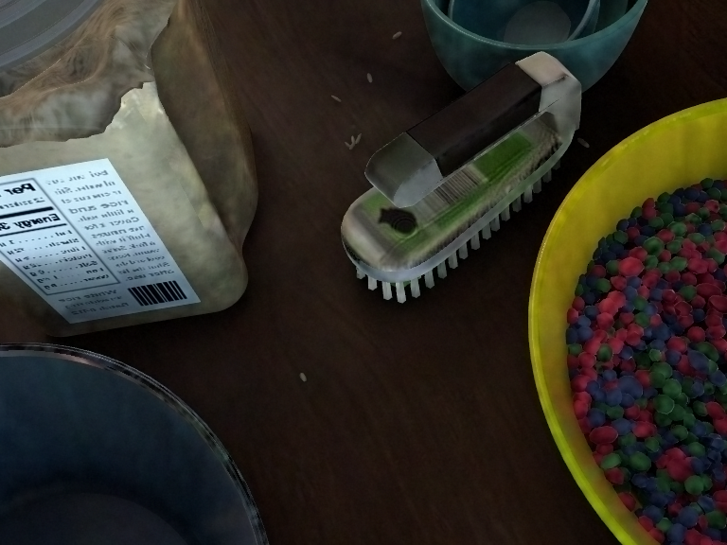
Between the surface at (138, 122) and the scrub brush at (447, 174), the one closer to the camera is the surface at (138, 122).
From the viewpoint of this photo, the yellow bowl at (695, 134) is 9.8in away.
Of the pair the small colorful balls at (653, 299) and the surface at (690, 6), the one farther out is the surface at (690, 6).
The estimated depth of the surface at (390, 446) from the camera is 10.5in.
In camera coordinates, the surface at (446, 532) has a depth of 9.9in.
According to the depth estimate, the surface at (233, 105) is 11.3in from the camera.
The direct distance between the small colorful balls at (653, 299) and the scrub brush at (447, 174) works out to 3.1in.
